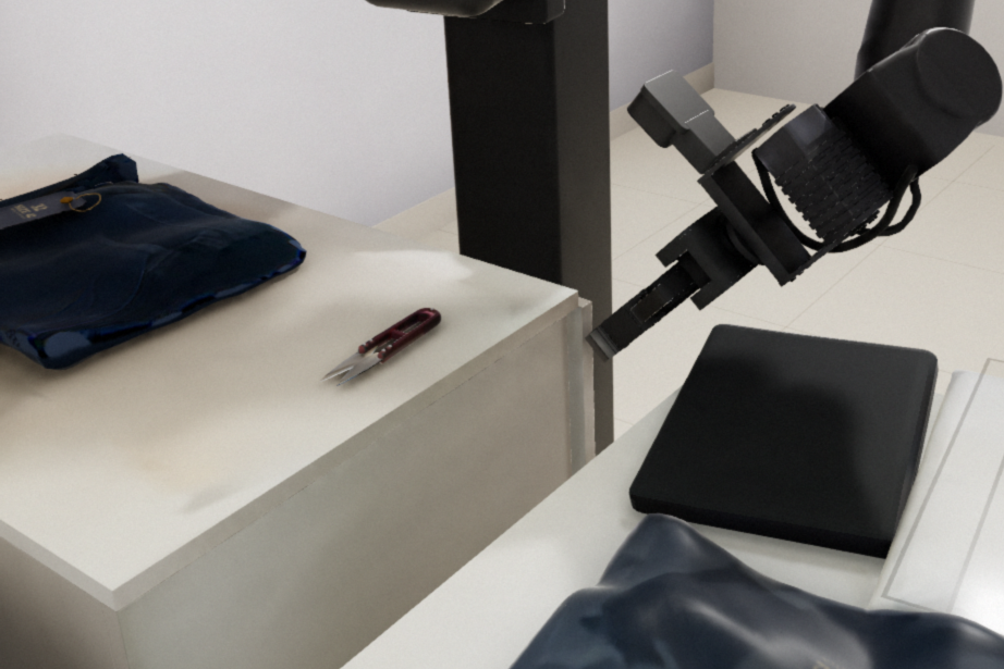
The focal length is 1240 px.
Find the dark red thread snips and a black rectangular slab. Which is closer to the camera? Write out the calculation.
Dark red thread snips: pixel (432, 319), depth ≈ 93.8 cm
Black rectangular slab: pixel (750, 457), depth ≈ 84.3 cm
Depths: 84.3 < 93.8
Closer to the camera: black rectangular slab
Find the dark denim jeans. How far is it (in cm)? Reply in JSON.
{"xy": [100, 273], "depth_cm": 98.4}
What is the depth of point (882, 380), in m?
0.927
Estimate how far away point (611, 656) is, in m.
0.633
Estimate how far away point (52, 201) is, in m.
1.090
